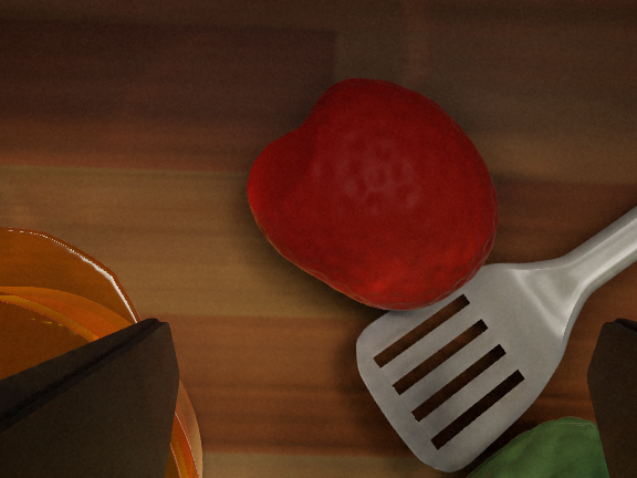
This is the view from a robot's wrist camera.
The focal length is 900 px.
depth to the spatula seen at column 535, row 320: 182 mm
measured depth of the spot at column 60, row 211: 188 mm
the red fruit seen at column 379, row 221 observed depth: 148 mm
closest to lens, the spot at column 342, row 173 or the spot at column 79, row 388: the spot at column 79, row 388
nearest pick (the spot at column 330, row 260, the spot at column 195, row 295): the spot at column 330, row 260
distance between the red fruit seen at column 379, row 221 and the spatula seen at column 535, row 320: 52 mm
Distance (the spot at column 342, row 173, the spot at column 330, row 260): 16 mm
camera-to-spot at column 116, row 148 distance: 187 mm
